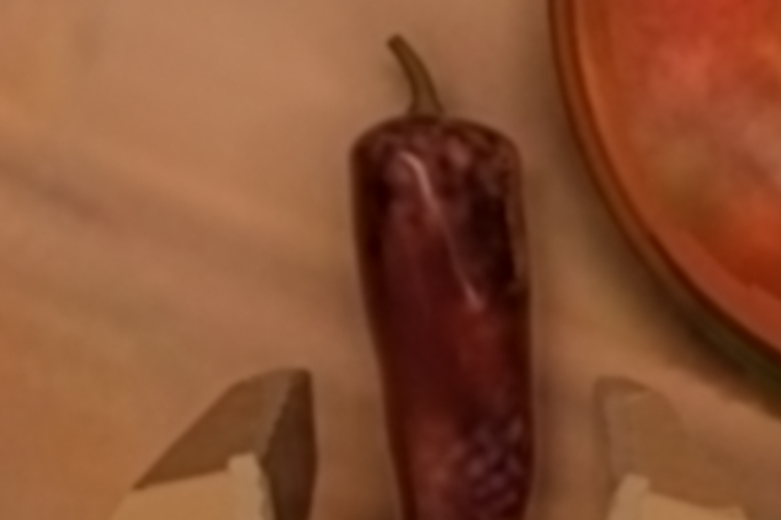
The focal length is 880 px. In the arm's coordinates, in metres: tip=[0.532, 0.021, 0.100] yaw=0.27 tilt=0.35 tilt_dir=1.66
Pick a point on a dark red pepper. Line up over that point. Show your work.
Dark red pepper: pixel (475, 493)
Going straight down, the gripper lands at: (442, 386)
Offset right in the picture ~ 0.008 m
Offset up in the picture ~ -0.025 m
Picture right, in the arm's axes = (cos(yaw), sin(yaw)) = (cos(0.27), sin(0.27)) = (0.964, 0.267)
Picture up, in the arm's axes = (-sin(yaw), cos(yaw)) = (-0.267, 0.964)
Move = offset right * picture right + offset up * picture up = 0.008 * (0.964, 0.267) + (-0.025) * (-0.267, 0.964) = (0.014, -0.022) m
Target = tip + move = (0.532, 0.021) + (0.014, -0.022) = (0.546, -0.001) m
Length of the move = sqrt(0.014**2 + (-0.022)**2) = 0.026 m
Lined up already (within 0.02 m)? 0.026 >= 0.02, so no
